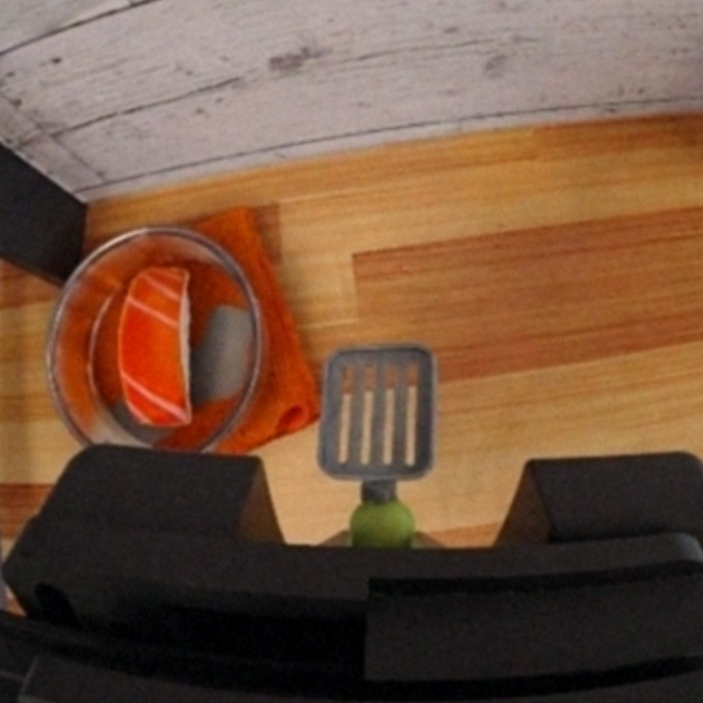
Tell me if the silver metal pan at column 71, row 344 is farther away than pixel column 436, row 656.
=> yep
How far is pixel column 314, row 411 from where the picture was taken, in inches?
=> 9.3 inches
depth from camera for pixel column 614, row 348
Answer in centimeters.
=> 22.9 centimeters
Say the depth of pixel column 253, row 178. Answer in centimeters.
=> 26.5 centimeters
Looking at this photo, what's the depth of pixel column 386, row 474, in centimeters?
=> 15.5 centimeters
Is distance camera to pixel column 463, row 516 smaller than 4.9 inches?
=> nope
